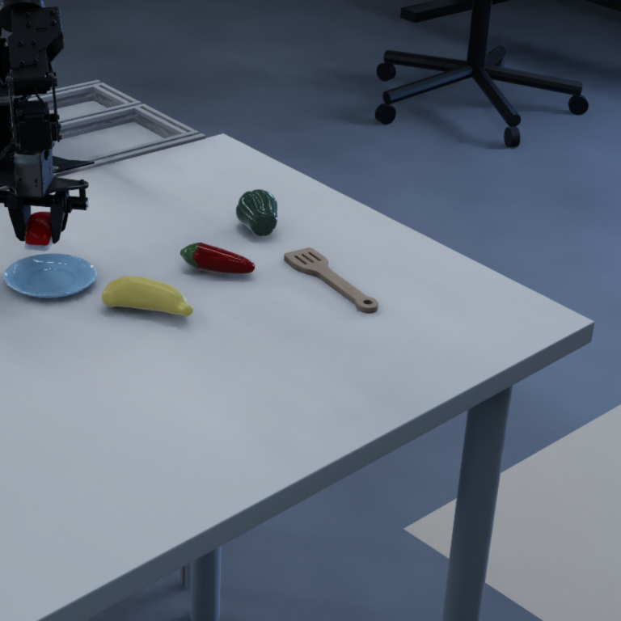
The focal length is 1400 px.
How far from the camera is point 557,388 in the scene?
2.730m

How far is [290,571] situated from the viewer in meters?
2.204

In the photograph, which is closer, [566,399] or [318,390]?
[318,390]

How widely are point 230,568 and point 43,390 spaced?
1.003 metres

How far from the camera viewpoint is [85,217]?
158.8 cm

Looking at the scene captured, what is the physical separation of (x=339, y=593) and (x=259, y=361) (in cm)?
92.6

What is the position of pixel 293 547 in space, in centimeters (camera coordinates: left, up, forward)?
(2.7, -38.2, 225.5)

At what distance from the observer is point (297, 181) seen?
1707mm

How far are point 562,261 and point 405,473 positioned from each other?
0.961 meters

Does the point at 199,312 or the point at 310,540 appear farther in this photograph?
the point at 310,540

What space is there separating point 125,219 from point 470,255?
5.709ft

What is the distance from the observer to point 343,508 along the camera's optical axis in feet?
7.726

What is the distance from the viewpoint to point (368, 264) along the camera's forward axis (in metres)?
1.521

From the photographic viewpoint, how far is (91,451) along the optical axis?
1.184 metres

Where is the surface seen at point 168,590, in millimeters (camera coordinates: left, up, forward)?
(218, -430, 2148)

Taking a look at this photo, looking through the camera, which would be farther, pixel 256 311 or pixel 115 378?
pixel 256 311

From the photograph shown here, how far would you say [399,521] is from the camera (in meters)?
2.330
